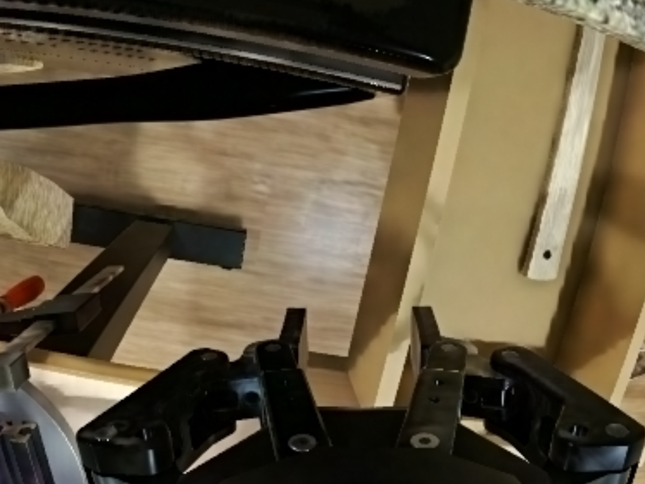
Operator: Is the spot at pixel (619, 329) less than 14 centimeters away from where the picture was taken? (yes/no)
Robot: No.
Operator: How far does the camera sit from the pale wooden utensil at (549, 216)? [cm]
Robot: 36.2
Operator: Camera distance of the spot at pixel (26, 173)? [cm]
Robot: 33.1
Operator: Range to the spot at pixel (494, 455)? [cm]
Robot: 11.3
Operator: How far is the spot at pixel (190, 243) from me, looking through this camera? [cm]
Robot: 101.3
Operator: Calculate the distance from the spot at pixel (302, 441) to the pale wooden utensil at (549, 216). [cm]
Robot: 30.5
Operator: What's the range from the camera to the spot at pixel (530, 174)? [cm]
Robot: 36.5
